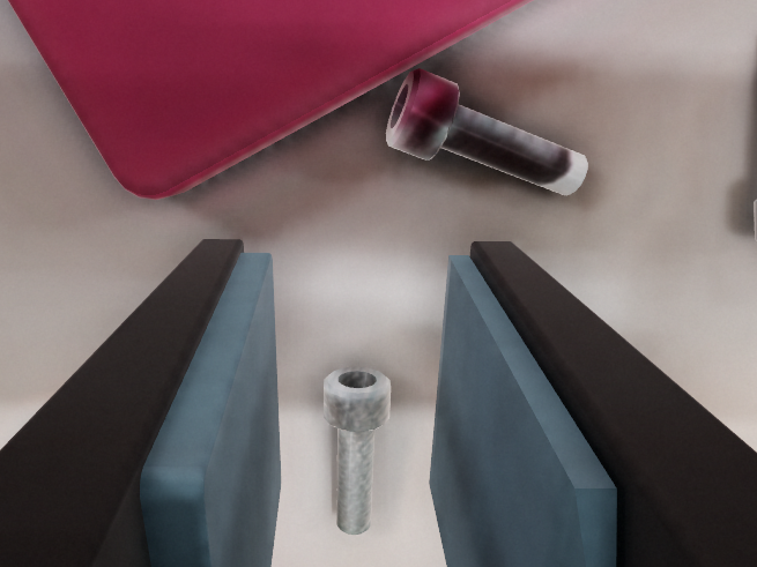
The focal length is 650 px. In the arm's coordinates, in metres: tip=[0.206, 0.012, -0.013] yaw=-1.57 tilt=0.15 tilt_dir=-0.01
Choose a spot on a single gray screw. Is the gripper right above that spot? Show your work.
Single gray screw: at (357, 409)
Where the gripper would land: (349, 321)
Error right in the image ≈ 0.001 m
Error up in the image ≈ -0.010 m
Image right, in the arm's axes = (cos(yaw), sin(yaw)) = (cos(-1.57), sin(-1.57)) = (0.001, -1.000)
Image up, in the arm's axes = (-sin(yaw), cos(yaw)) = (1.000, 0.001)
Move = error right × image right + error up × image up = 0.001 × (0.001, -1.000) + (-0.010) × (1.000, 0.001) = (-0.010, -0.001) m
Goal = tip + move = (0.206, 0.012) + (-0.010, -0.001) = (0.196, 0.011) m
Distance to move = √((-0.010)² + (-0.001)²) = 0.010 m
Lined up (within 0.02 m)? 0.010 < 0.02, so yes
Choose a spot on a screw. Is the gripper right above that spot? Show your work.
Screw: at (432, 96)
Where the gripper would land: (349, 321)
Error right in the image ≈ 0.009 m
Error up in the image ≈ 0.030 m
Image right, in the arm's axes = (cos(yaw), sin(yaw)) = (cos(-1.57), sin(-1.57)) = (0.001, -1.000)
Image up, in the arm's axes = (-sin(yaw), cos(yaw)) = (1.000, 0.001)
Move = error right × image right + error up × image up = 0.009 × (0.001, -1.000) + 0.030 × (1.000, 0.001) = (0.030, -0.009) m
Goal = tip + move = (0.206, 0.012) + (0.030, -0.009) = (0.236, 0.003) m
Distance to move = √(0.030² + (-0.009)²) = 0.031 m
Lined up (within 0.02 m)? 0.031 ≥ 0.02, so no
